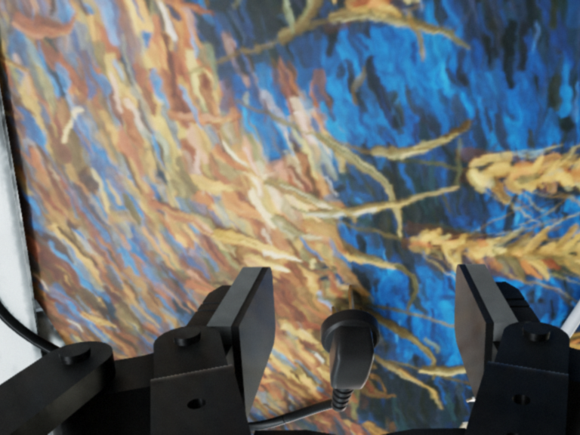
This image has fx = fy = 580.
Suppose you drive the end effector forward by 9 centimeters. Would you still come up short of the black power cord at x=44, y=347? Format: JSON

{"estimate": true}

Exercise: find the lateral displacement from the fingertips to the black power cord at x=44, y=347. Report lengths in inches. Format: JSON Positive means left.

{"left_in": 7.4}

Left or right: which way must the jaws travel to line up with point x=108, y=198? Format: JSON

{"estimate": "left"}

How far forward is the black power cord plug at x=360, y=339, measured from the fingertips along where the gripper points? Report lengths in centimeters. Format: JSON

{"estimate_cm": 13.5}

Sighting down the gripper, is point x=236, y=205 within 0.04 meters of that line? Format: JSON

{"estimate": false}

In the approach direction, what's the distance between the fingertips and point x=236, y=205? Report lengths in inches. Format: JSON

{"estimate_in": 6.3}

